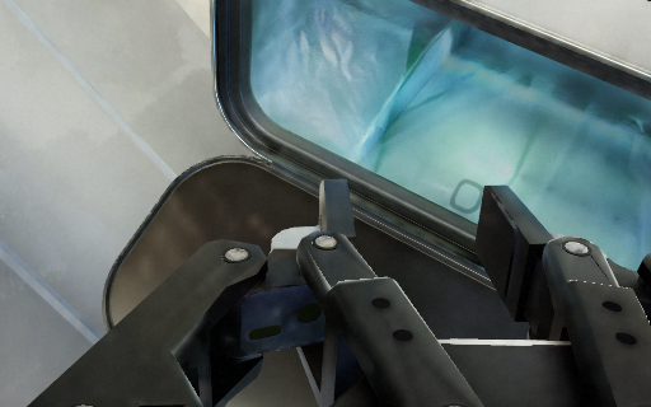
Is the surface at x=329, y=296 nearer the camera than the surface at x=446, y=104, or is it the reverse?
Closer: the surface at x=329, y=296

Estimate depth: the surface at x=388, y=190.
Somewhere near 28.7 centimeters.

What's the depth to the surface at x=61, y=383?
Estimated at 8.3 centimeters.

